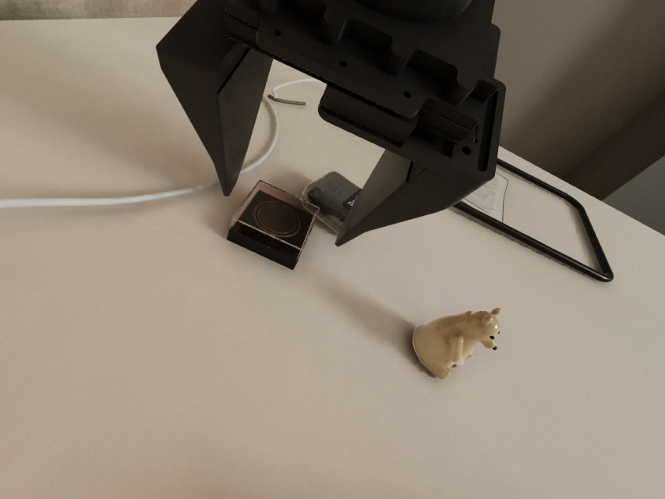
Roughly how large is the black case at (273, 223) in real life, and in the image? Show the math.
True size ≈ 4.1 cm
Opposite edges: (238, 207), (307, 239)
Apparent size = √((307 − 238)² + (239 − 207)²) = 76 px
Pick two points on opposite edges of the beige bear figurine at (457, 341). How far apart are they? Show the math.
True size ≈ 4.0 cm
Opposite edges: (417, 357), (499, 326)
Apparent size = √((499 − 417)² + (357 − 326)²) = 88 px
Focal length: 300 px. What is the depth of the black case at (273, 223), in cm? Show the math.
Distance from the camera = focal length × true size ÷ apparent size = 300 × 4.1 ÷ 76 = 16.2 cm
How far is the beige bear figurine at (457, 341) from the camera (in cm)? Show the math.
Distance from the camera = focal length × true size ÷ apparent size = 300 × 4.0 ÷ 88 = 13.6 cm
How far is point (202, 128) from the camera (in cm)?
12.3
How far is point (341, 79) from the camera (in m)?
0.08
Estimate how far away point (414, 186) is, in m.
0.11
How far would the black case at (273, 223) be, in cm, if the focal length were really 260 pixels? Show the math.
Distance from the camera = focal length × true size ÷ apparent size = 260 × 4.1 ÷ 76 = 14.0 cm
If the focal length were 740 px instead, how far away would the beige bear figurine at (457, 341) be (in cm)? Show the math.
Distance from the camera = focal length × true size ÷ apparent size = 740 × 4.0 ÷ 88 = 33.6 cm
